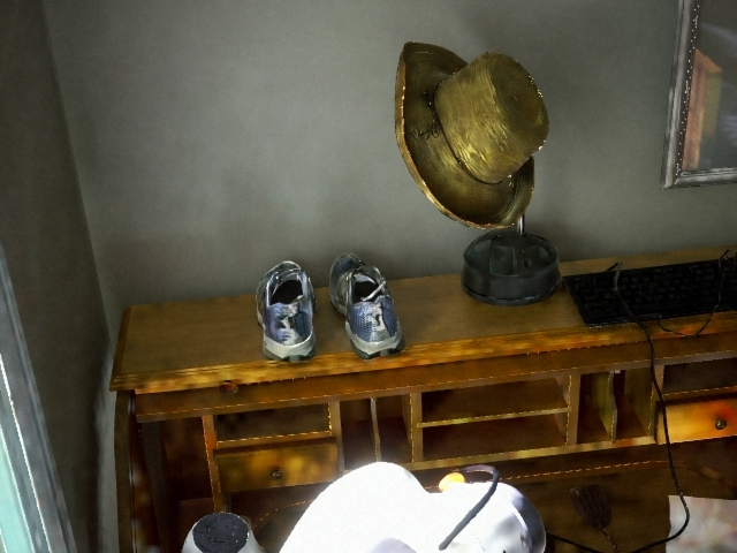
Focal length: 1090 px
Going by depth from the camera, is pixel (196, 274) the nearer one relative to the sneaker at (379, 332)?
nope
Is the spatula at (606, 515) nearer the camera than the hat at (491, 126), or is it the reverse?
the hat
Find the depth of pixel (210, 135).
1.81 metres
Would you say pixel (258, 340) sits under 1.1 metres away from the camera?
nope
distance camera pixel (295, 364)
1.73 metres
If I'm looking through this camera, how far away is pixel (670, 411)?
1.88 metres
In this photo, does pixel (57, 67) lie less than 3.8 metres from the point the shot was taken from?
yep
